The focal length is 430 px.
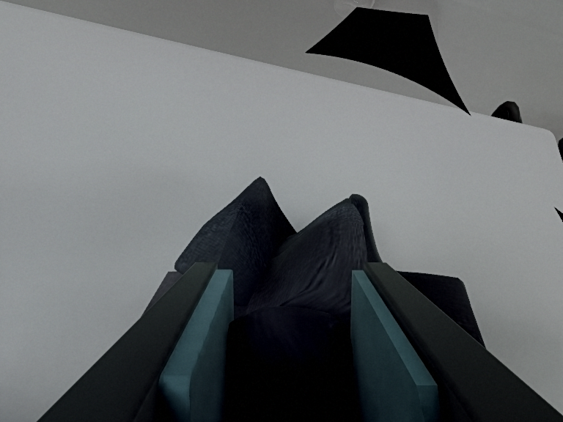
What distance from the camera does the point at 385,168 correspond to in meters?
0.256

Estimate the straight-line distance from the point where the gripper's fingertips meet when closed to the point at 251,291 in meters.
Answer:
0.041

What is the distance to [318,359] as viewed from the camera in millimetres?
73

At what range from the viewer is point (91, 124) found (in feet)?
0.733

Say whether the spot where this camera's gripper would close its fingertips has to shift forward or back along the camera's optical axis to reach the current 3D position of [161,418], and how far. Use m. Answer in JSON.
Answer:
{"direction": "back", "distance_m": 0.039}

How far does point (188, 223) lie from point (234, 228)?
0.267 feet

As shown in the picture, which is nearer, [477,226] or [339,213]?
[339,213]

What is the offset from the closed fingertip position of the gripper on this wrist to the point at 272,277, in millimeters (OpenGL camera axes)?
(-4, 6, -41)

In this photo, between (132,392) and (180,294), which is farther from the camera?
(180,294)

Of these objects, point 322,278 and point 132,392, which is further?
point 322,278

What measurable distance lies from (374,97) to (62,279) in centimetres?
20.9

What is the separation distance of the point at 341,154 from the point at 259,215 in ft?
0.385

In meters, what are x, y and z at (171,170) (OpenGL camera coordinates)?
(-0.056, 0.021, -0.222)

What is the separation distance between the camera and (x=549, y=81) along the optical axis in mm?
949

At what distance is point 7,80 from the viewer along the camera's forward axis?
0.225 meters

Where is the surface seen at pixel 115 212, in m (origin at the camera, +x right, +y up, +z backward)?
(-0.078, -0.001, -0.204)

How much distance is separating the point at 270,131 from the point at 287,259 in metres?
0.141

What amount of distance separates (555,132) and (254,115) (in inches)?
42.52

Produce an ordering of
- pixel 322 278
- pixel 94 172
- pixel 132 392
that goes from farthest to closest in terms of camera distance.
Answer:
pixel 94 172
pixel 322 278
pixel 132 392

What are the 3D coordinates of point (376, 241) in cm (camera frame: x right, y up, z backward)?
(5.0, -1.6, -23.0)

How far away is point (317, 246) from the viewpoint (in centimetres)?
11.0

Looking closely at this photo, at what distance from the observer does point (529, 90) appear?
0.977m

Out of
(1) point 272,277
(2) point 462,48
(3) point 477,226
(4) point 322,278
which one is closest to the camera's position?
(4) point 322,278

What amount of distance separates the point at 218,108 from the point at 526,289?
199 millimetres

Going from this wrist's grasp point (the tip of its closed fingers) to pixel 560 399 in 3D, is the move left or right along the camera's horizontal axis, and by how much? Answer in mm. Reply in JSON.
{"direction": "right", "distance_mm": 135}

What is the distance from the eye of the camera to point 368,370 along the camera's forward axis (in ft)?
0.209

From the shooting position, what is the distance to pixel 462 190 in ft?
0.858
